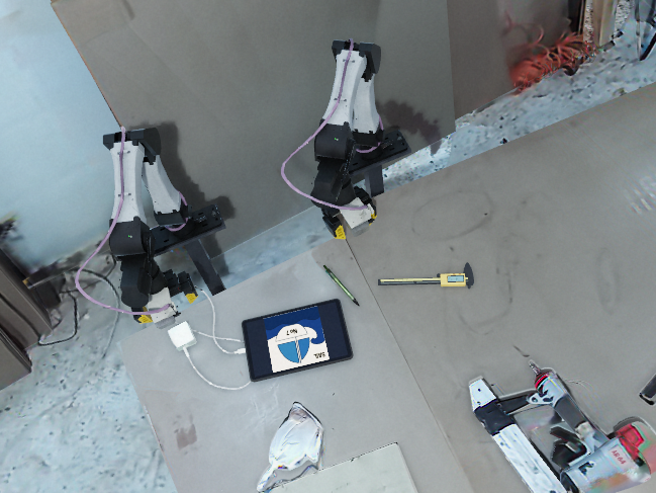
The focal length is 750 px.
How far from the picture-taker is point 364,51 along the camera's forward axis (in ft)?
5.361

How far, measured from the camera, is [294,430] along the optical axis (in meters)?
1.673

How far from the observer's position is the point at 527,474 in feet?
5.115

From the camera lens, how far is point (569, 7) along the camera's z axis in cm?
299.3

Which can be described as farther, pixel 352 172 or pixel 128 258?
pixel 352 172

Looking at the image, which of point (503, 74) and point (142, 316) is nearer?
point (142, 316)

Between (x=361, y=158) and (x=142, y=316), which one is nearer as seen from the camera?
(x=142, y=316)

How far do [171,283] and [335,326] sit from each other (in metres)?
0.407

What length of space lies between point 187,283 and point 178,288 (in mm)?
26

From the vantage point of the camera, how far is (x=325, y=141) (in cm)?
159.4

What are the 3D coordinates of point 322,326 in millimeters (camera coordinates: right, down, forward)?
(-12, 194, 1812)

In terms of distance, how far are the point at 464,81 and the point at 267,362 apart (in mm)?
1666

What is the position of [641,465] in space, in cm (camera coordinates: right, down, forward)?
(62.2, 43.3, 148.8)

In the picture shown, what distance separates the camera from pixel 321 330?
5.927ft

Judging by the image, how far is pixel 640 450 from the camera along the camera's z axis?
4.889 ft

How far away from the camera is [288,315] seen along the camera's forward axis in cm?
183.6

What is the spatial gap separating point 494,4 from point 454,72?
290 millimetres

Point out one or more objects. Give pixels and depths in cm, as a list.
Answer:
- white charger adapter (177, 337): 182.7 cm
- black tablet (273, 335): 181.3 cm
- long black strip (647, 391): 164.8 cm
- nail gun (627, 461): 149.2 cm
- white plastic bag (307, 430): 167.4 cm
- yellow digital caliper (443, 278): 183.5 cm
